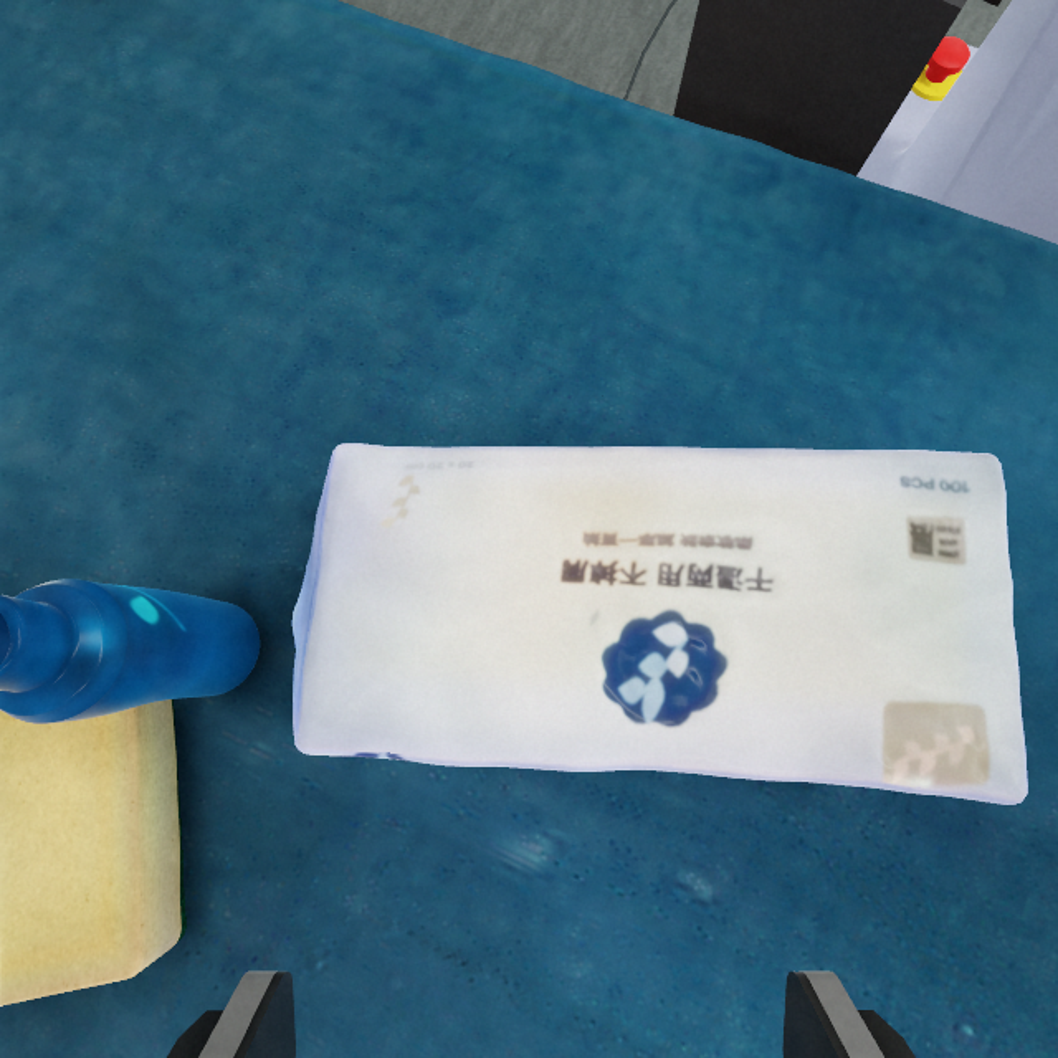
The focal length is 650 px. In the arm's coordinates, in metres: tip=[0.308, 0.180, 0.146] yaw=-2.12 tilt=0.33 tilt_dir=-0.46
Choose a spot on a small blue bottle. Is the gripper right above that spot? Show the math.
Small blue bottle: pixel (119, 650)
Spot straight below the gripper: (544, 810)
Offset right in the picture ≈ -0.119 m
Offset up in the picture ≈ 0.061 m
Picture right, in the arm's axes = (cos(yaw), sin(yaw)) = (cos(-2.12), sin(-2.12)) = (-0.522, -0.853)
Picture up, in the arm's axes = (-sin(yaw), cos(yaw)) = (0.853, -0.522)
Move = offset right · picture right + offset up · picture up = -0.119 · (-0.522, -0.853) + 0.061 · (0.853, -0.522) = (0.114, 0.070) m
Goal = tip + move = (0.308, 0.180) + (0.114, 0.070) = (0.422, 0.250) m
Length of the move = √(0.114² + 0.070²) = 0.134 m
Lined up (within 0.02 m)? 0.134 ≥ 0.02, so no
